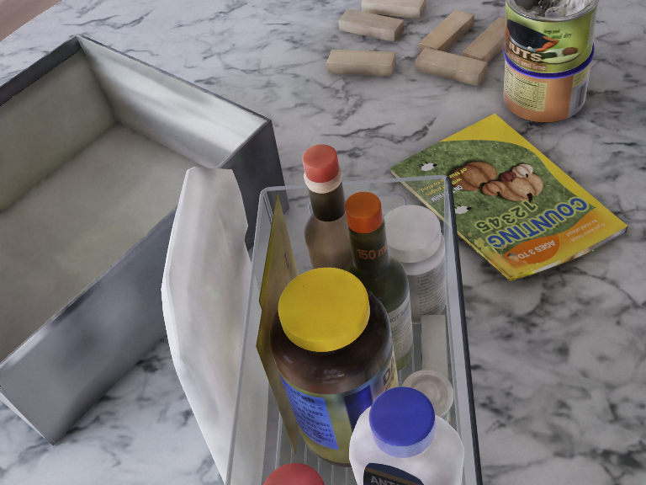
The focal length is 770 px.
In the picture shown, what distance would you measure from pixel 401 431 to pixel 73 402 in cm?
30.6

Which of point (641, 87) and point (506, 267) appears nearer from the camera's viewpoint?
point (506, 267)

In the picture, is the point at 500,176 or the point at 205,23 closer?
the point at 500,176

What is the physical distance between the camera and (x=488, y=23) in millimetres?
906

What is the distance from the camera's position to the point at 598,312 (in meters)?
0.634

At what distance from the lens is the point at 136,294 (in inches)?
24.38

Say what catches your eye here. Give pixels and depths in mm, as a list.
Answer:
- book [534, 201]: 706 mm
- wooden block [473, 66]: 834 mm

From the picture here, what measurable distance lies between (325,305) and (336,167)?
0.357ft

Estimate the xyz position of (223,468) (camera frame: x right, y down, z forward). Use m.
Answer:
(-0.064, 0.146, 0.494)

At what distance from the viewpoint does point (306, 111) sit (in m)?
0.847

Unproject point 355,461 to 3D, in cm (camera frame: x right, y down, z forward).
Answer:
(2.0, 13.6, 47.4)

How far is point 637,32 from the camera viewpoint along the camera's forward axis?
85.9 cm

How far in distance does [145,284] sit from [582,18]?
0.451 metres

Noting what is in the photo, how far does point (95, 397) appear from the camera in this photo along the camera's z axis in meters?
0.637

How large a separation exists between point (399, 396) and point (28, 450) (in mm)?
341

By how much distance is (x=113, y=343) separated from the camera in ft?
2.048

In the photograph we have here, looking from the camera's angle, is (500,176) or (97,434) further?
(500,176)

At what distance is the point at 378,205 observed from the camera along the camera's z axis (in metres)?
0.493
